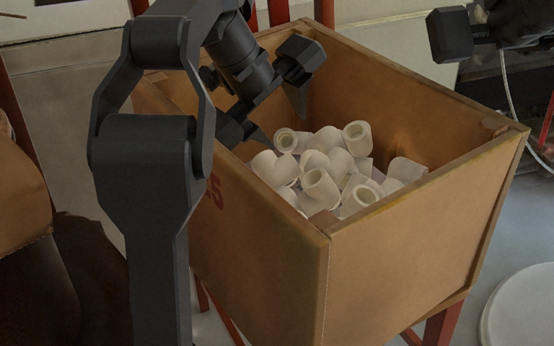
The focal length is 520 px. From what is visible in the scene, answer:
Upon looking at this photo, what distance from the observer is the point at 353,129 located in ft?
2.276

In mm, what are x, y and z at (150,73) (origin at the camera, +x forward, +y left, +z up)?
(697, 168, 133)

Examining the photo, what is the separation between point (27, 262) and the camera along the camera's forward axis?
54.8 cm

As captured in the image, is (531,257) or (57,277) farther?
(531,257)

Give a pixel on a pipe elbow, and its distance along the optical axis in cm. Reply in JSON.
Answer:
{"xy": [326, 197], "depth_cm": 60.4}

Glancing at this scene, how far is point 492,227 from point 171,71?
0.470 meters

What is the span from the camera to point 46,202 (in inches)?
16.83

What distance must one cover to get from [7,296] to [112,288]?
0.720ft

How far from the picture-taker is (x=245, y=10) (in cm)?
62.4

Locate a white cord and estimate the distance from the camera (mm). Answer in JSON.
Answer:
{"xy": [513, 114], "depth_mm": 1177}

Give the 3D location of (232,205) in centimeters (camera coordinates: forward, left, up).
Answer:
(56.2, 4.8, -3.5)

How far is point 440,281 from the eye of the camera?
67.1 cm

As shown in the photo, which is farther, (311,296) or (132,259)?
(311,296)

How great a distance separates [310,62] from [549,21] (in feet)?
0.873

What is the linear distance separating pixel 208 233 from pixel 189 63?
1.082 ft

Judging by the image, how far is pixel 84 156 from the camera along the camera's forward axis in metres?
1.033

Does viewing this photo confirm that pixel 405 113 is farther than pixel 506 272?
No

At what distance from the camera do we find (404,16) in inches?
42.01

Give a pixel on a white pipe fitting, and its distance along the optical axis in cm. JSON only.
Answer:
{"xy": [285, 166], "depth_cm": 63.6}

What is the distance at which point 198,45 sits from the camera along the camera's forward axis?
404mm
